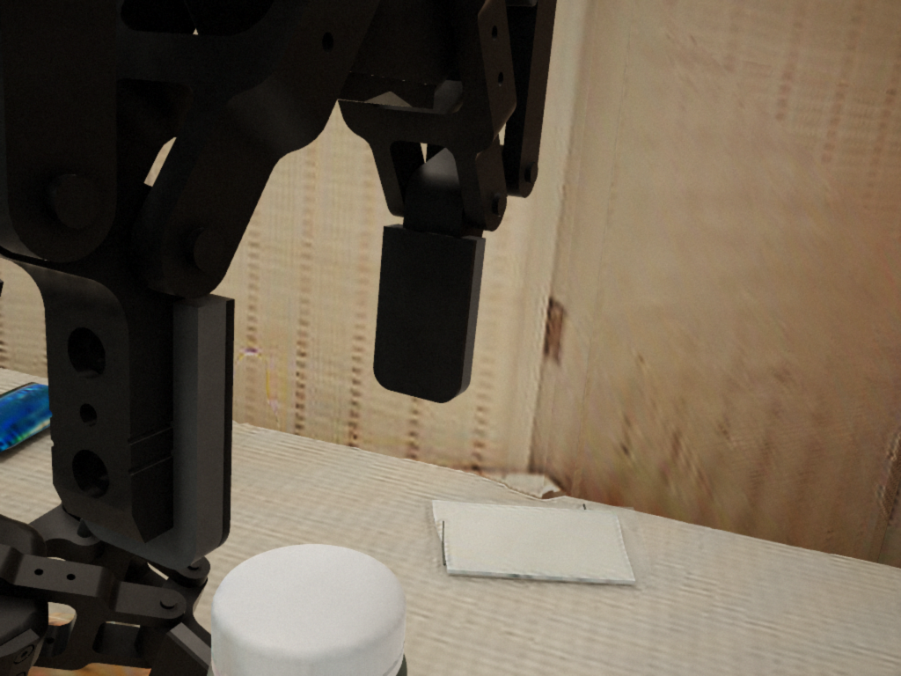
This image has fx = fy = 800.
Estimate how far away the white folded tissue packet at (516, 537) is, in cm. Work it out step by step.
Real size ≈ 14.5 cm
Opposite edges: (438, 533), (644, 545)
Size in the image = √((644 − 438)² + (545 − 533)²) = 206 px
Depth = focal length × real size / size in the image = 800 × 14.5 / 206 = 56.3 cm
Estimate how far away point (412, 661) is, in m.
0.423
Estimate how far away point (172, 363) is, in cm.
10.0
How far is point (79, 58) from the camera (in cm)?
7.4
